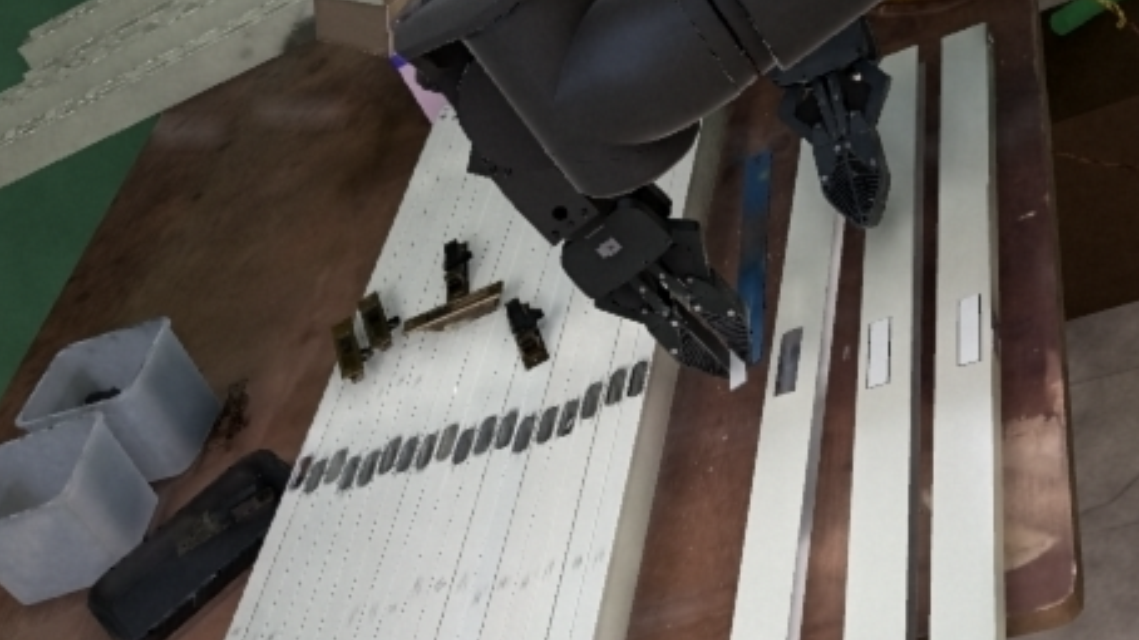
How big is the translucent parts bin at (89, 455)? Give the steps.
Actual size ≈ 29.0 cm
Opposite edges: (1, 584), (177, 339)
Size in pixels = √((177 - 1)² + (584 - 339)²) = 302 px
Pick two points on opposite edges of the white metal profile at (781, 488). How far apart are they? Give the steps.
Actual size ≈ 4.4 cm
Opposite edges: (752, 484), (815, 493)
Size in pixels = √((815 - 752)² + (493 - 484)²) = 64 px
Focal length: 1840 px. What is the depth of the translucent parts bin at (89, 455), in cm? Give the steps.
Depth = focal length × actual size / size in pixels = 1840 × 29.0 / 302 = 176.7 cm
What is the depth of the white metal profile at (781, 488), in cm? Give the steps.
Depth = focal length × actual size / size in pixels = 1840 × 4.4 / 64 = 126.5 cm
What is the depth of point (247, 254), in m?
2.099
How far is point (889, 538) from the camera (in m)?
1.197
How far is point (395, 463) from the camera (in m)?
1.534
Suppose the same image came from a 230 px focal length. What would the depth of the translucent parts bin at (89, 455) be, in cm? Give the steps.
Depth = focal length × actual size / size in pixels = 230 × 29.0 / 302 = 22.1 cm
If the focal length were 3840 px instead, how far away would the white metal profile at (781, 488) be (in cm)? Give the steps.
Depth = focal length × actual size / size in pixels = 3840 × 4.4 / 64 = 264.0 cm
